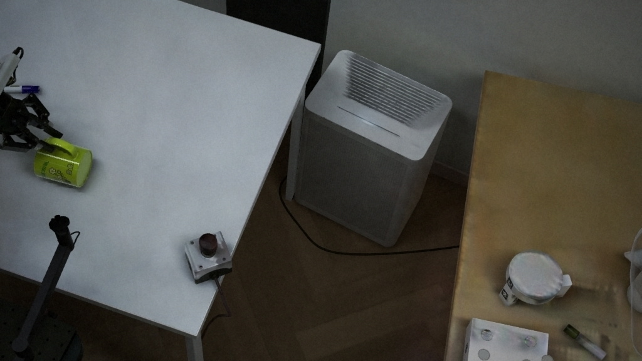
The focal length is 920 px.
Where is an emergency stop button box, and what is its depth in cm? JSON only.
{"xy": [215, 257], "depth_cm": 187.0}
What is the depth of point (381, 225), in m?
2.686
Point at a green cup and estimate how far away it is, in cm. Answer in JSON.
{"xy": [53, 166], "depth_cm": 193.1}
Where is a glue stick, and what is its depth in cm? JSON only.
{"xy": [589, 346], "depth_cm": 192.9}
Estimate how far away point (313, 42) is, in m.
2.243
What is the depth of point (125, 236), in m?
1.941
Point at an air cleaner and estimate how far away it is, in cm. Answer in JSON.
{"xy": [363, 178], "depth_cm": 253.5}
